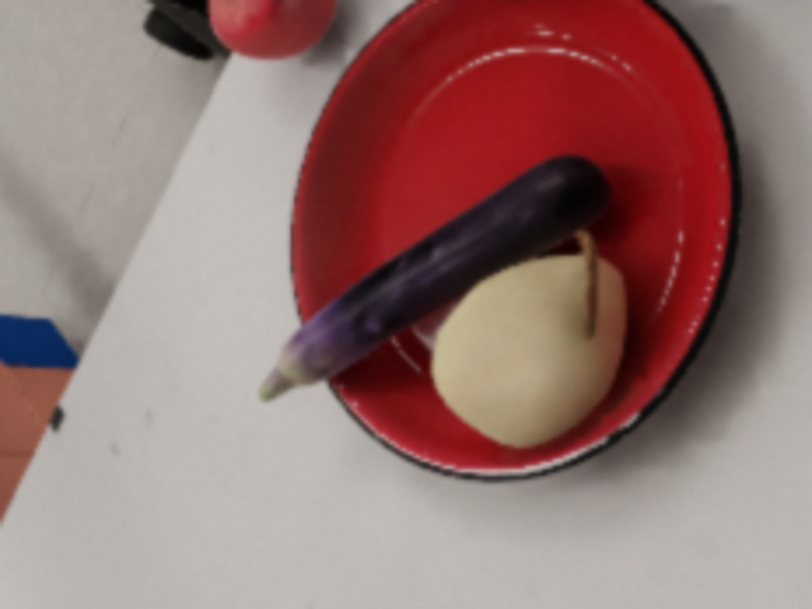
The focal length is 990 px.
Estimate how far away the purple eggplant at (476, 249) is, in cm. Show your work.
Physical span ≈ 20.1 cm
Edge pixels: (259, 392), (601, 169)
Span in the image = √((601 - 259)² + (392 - 169)²) = 408 px
Distance from the camera = focal length · physical span / span in the image = 990 · 20.1 / 408 = 48.8 cm
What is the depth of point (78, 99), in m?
1.779
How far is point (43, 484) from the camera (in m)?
0.715
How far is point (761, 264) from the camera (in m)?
0.412
